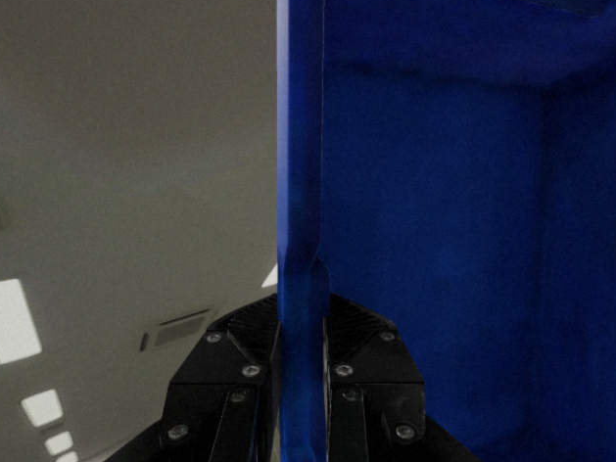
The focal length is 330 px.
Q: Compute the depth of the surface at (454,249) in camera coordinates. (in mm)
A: 222 mm.
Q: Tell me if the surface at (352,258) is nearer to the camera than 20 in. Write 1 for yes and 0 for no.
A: 1
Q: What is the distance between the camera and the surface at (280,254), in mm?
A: 113 mm.
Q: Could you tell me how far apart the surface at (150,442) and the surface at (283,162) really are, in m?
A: 0.078 m.
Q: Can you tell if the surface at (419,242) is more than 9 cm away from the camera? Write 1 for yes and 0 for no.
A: 1
